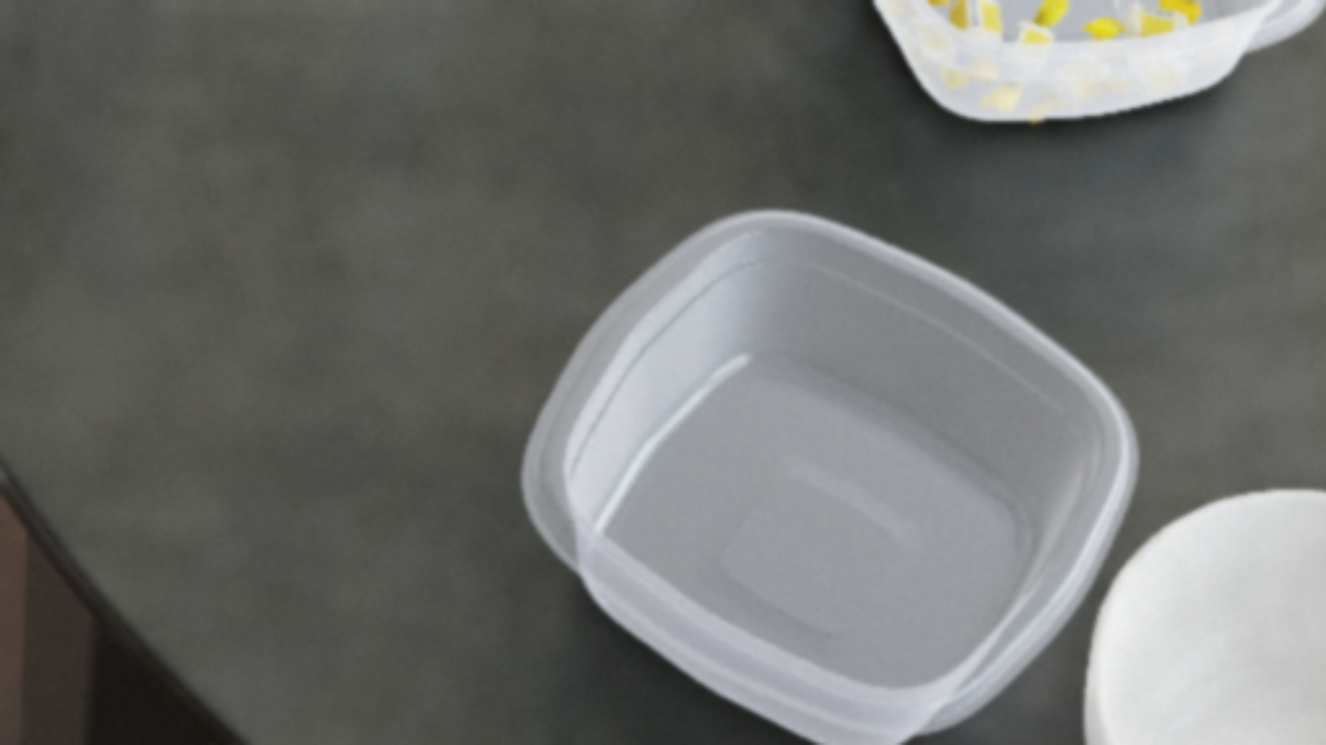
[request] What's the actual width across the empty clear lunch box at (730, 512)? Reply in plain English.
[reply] It measures about 0.6 feet.
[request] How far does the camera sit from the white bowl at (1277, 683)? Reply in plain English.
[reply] Somewhere near 4.7 feet.
